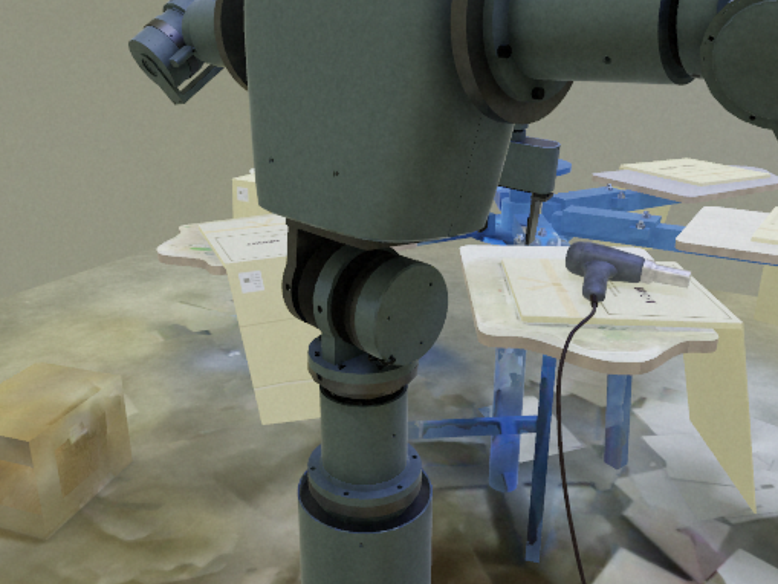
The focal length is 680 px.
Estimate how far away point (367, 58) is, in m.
0.565
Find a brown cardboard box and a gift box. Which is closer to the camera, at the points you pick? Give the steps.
Brown cardboard box: at (25, 459), depth ≈ 188.9 cm
Gift box: at (729, 396), depth ≈ 116.1 cm
Comparison: 116.1 < 188.9
Closer to the camera: gift box
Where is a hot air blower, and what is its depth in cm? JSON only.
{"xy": [602, 259], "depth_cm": 120.3}
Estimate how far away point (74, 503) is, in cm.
205.9
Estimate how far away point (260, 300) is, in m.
1.401
